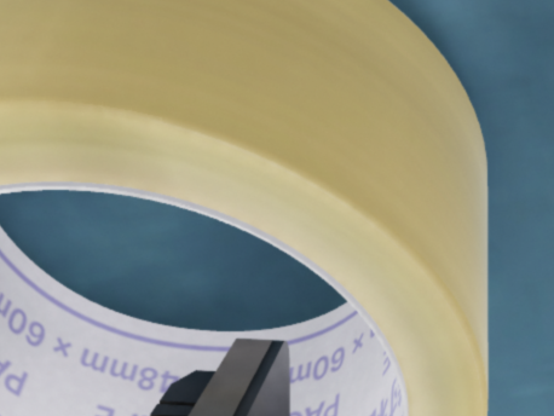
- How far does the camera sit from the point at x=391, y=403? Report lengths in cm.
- 16.9 cm.
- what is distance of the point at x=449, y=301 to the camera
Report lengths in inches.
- 5.3 in.
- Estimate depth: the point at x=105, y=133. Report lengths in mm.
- 126 mm.
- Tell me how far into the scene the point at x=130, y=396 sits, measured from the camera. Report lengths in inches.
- 8.0 in.
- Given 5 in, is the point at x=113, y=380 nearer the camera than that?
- No.
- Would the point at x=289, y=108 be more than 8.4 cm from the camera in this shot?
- Yes.
